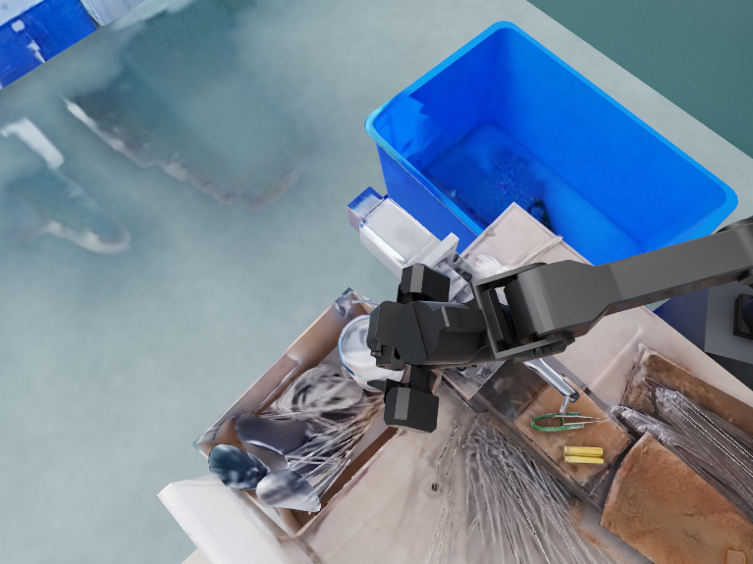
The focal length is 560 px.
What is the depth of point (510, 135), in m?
1.471
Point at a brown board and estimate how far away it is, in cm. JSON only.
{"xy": [651, 487], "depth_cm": 71.7}
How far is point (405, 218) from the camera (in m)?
0.730
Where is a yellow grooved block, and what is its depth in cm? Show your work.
Position in the image: (591, 453)
Edges: (563, 455), (601, 455)
Apparent size = 601 - 563 = 38 px
Actual size: about 5.0 cm
Distance = focal length * actual size / apparent size = 560 * 5.0 / 38 = 73.7 cm
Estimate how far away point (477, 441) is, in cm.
78.3
